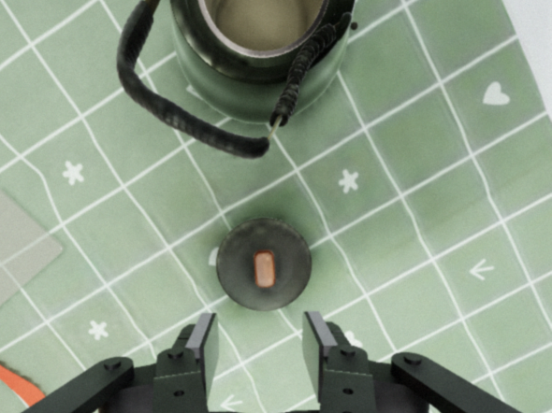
How should I move, left or right, to get my gripper in line with the spot at (522, 207)? For the spot at (522, 207), it's right.
Compute the x-y correction (gripper frame, no approach) needed to point the gripper at the dark pot lid seen at (245, 274). About 0.8 cm to the left and 1.3 cm up.
If the hand keeps moving straight where it points, how far until the fingertips are level with the spot at (277, 335)? Roughly 7.9 cm ahead of the tips.
Lateral offset direction of the spot at (124, 226) relative to the TCP: left or right? I'm going with left.
You're trying to reach the spot at (277, 335). Move left or right? Looks like right.
Determine the axial distance between the fingertips and the dark green pot seen at (271, 92). Still 2.8 cm.
